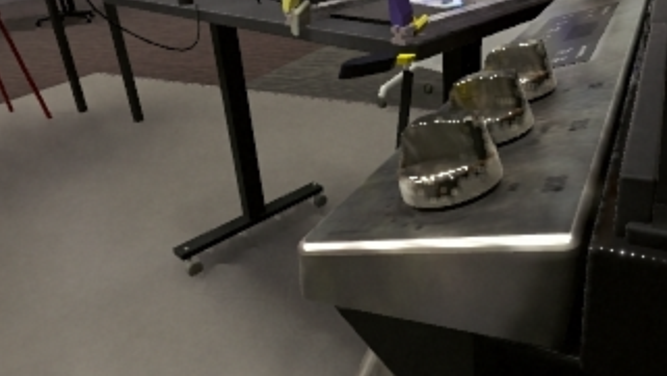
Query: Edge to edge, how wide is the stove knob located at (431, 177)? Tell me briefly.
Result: Side to side, the width of the stove knob located at (431, 177) is about 48 millimeters.
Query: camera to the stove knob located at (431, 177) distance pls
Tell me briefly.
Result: The stove knob located at (431, 177) is at a depth of 240 millimeters.
